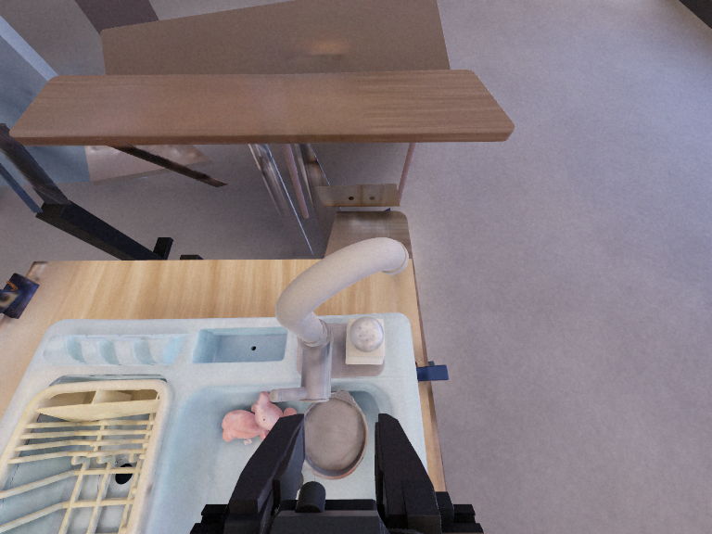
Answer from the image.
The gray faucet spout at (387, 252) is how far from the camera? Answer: 13.1 cm.
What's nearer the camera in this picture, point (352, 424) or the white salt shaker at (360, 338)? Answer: The white salt shaker at (360, 338).
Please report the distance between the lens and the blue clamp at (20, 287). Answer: 35.8 cm.
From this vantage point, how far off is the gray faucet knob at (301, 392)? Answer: 19.0 cm.
